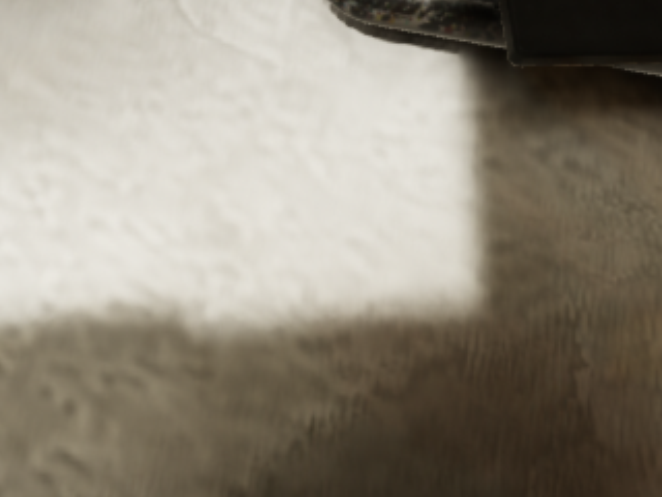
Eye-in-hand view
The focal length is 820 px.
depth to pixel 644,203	4.1 inches
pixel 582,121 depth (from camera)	4.1 inches
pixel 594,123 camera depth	4.1 inches
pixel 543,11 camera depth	3.7 inches
